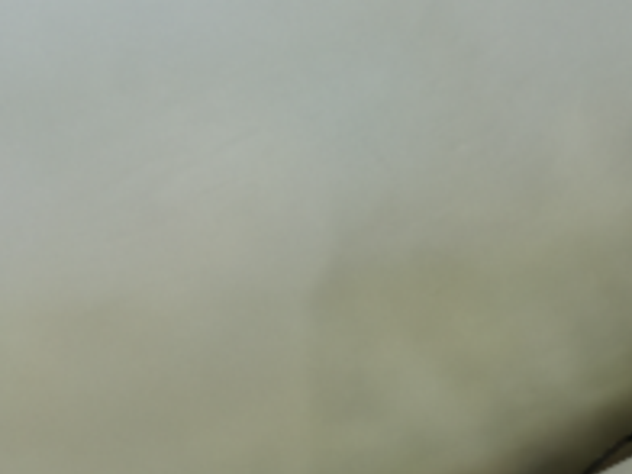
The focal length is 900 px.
Between the spot at [282, 108] and the spot at [604, 185], the one that lies farther from the camera is the spot at [604, 185].
The image puts the spot at [220, 465] at a depth of seventy-seven centimetres.
From the camera's viewpoint, the closer of the spot at [14, 427] and the spot at [37, 211] is the spot at [37, 211].
The camera is separated from the spot at [191, 220] by fifty-nine centimetres.
The spot at [604, 185] and the spot at [191, 220] are twenty-nine centimetres apart.
As the crow flies, the spot at [220, 465] to the spot at [282, 108] is thirty-six centimetres.
